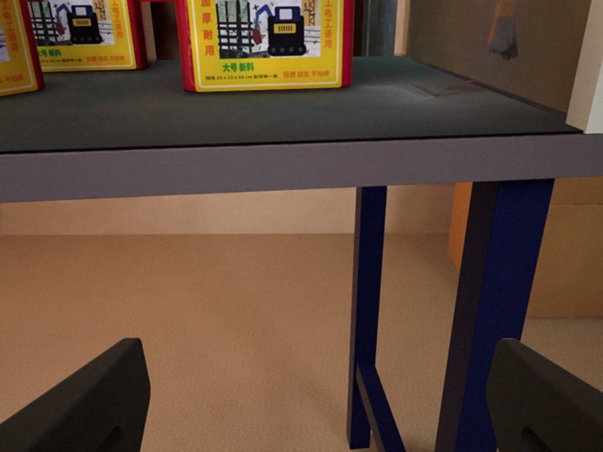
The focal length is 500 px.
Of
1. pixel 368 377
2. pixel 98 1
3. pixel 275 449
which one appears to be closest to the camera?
pixel 98 1

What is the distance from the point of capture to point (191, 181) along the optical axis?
0.964 feet

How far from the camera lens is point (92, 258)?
5.666 ft

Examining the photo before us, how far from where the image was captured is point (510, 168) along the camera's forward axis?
0.312 meters

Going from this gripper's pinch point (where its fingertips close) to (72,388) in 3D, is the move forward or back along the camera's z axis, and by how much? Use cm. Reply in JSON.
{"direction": "back", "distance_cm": 2.4}

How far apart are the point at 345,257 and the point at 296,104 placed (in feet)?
4.451

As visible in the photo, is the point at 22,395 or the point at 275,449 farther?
the point at 22,395

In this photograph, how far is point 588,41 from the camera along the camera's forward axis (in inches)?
11.85

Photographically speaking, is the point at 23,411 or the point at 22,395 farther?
the point at 22,395

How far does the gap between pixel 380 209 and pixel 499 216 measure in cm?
43.3

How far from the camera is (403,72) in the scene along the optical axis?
1.779ft

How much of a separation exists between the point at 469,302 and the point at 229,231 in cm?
154.9

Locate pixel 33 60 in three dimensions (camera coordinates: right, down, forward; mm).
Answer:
(-233, -144, 439)

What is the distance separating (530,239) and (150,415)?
3.132 feet

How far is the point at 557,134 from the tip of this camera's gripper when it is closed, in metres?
0.277

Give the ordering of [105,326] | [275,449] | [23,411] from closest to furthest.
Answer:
[23,411] → [275,449] → [105,326]

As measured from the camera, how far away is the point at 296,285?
1.557 meters

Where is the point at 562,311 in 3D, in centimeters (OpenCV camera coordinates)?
(71.6, 23.4, 138.5)

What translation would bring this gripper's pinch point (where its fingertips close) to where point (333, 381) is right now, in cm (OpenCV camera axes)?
(7.0, 33.5, 107.9)

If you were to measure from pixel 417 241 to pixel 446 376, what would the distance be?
1410mm

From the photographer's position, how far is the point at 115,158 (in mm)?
284

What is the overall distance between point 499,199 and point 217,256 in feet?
4.787

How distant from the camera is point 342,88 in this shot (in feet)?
1.488

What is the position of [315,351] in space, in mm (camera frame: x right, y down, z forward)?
(35, 316, 1269)

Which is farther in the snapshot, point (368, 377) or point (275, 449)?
point (275, 449)

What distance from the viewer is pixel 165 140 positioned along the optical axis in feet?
0.965

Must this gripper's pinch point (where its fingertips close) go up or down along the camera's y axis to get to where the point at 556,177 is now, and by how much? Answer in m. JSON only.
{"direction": "up", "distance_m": 0.056}
